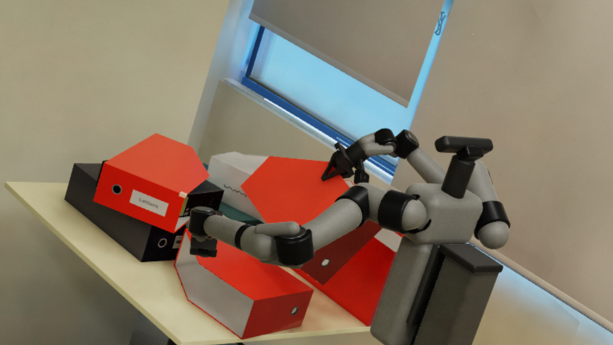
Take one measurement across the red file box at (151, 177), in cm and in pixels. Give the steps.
Actual size ≈ 24.6 cm
Edges: (107, 160), (189, 192)
Size in pixels = √((189 − 107)² + (192 − 160)²) = 88 px
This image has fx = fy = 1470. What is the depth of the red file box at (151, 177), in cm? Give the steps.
Depth = focal length × actual size ÷ size in pixels = 1470 × 24.6 ÷ 88 = 410.9 cm
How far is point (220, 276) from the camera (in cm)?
386.6
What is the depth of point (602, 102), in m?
4.490
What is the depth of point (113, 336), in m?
5.164
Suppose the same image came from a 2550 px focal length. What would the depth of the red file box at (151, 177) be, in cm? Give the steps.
Depth = focal length × actual size ÷ size in pixels = 2550 × 24.6 ÷ 88 = 712.8 cm
